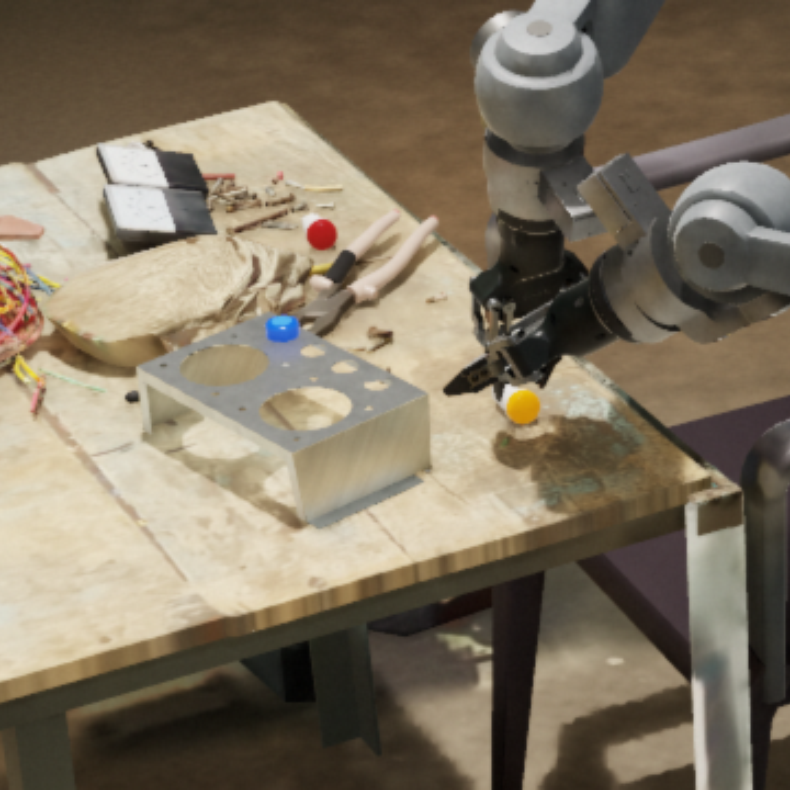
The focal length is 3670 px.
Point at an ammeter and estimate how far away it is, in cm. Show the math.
Location: (156, 167)
Opposite edges: (98, 159), (203, 178)
Size in the image = sqrt((203 - 98)^2 + (178 - 159)^2) = 107 px
True size ≈ 9.6 cm
Distance from the camera = focal length * true size / size in the image = 3670 * 9.6 / 107 = 329.3 cm
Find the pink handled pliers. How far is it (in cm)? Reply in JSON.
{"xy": [332, 292], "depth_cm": 312.6}
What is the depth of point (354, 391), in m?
2.86
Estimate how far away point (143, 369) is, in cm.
292.9
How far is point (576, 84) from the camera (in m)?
2.67
